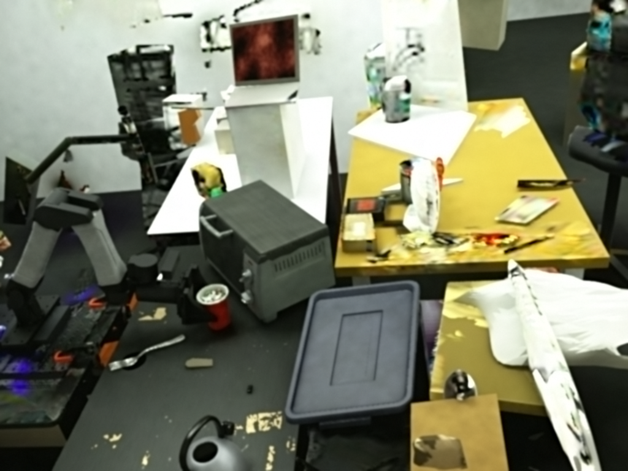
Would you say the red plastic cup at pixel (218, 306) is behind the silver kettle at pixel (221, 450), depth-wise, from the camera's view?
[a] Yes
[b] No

a

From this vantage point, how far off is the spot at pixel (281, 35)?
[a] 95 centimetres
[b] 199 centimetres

b

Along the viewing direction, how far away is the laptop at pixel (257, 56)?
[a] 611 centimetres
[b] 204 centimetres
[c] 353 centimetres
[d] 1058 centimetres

b

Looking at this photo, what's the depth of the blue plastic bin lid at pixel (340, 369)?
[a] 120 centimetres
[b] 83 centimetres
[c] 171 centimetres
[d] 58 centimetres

a

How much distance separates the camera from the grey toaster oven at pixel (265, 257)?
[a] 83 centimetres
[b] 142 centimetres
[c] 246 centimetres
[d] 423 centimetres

b

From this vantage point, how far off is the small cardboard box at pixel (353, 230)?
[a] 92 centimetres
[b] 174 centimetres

b

